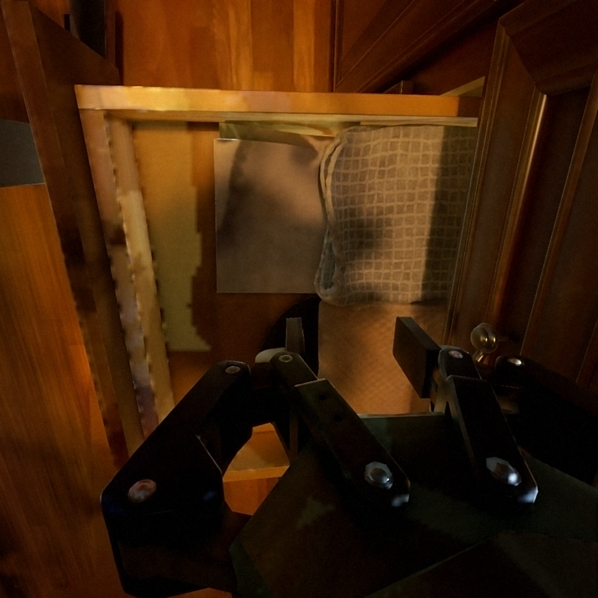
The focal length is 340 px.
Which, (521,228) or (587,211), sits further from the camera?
(521,228)

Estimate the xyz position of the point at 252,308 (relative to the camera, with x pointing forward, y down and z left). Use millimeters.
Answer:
(428, 11, 59)

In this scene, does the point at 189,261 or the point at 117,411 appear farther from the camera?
the point at 189,261

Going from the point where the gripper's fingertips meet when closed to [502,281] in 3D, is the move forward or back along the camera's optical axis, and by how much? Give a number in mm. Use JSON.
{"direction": "forward", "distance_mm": 83}

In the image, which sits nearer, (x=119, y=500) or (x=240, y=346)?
(x=119, y=500)

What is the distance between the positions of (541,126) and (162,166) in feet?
1.093

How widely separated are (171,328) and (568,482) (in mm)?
413

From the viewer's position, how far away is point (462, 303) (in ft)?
0.988

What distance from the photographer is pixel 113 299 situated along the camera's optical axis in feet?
1.078

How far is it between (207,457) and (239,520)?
0.048 feet

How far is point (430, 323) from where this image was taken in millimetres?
415

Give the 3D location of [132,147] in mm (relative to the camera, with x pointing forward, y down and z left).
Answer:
(343, -154, 169)

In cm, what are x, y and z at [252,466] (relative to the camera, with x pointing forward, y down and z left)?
(43.9, 21.8, 6.0)

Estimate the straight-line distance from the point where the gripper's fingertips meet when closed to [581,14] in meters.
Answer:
0.215

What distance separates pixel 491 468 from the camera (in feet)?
0.228

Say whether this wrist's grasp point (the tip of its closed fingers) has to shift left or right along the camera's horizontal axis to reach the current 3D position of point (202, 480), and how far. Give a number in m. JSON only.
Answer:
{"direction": "left", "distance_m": 0.045}

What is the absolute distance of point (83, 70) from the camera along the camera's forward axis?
0.289m

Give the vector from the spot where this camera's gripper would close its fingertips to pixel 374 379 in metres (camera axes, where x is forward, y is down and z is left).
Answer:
(0.264, 0.087, -0.073)

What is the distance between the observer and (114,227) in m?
0.313

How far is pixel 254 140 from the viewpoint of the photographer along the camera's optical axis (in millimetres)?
341

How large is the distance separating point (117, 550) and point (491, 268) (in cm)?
27.7

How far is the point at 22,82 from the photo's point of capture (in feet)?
0.768

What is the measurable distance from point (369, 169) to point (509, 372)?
288 mm

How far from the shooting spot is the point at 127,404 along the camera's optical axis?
0.353 meters

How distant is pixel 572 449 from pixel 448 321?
0.228 metres

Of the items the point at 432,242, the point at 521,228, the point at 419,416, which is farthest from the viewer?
the point at 432,242

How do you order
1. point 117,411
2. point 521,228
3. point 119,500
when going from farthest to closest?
point 117,411 > point 521,228 > point 119,500
